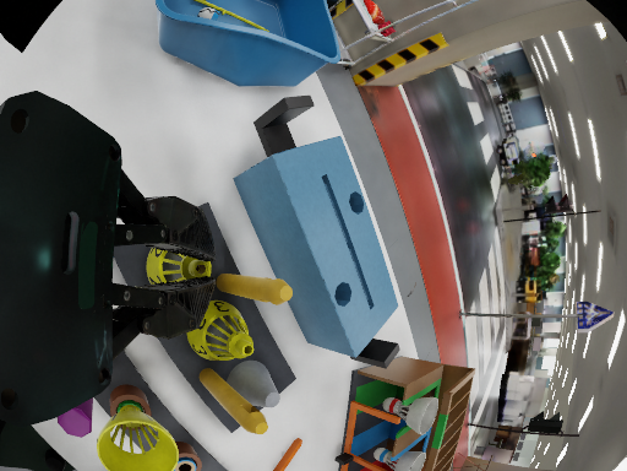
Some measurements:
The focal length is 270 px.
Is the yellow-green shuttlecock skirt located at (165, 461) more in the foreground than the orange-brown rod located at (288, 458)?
yes
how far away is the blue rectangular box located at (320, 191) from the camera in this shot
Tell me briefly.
Roughly 27.8 centimetres.
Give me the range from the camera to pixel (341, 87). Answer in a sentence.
It's about 175.7 centimetres away.
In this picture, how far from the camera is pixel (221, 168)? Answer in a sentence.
Pixel (221, 168) sits about 30.0 centimetres away.
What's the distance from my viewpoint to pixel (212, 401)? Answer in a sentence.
Its depth is about 24.9 centimetres.
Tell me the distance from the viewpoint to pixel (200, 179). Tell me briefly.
Depth: 28.2 centimetres.
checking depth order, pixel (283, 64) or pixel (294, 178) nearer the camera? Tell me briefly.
pixel (294, 178)
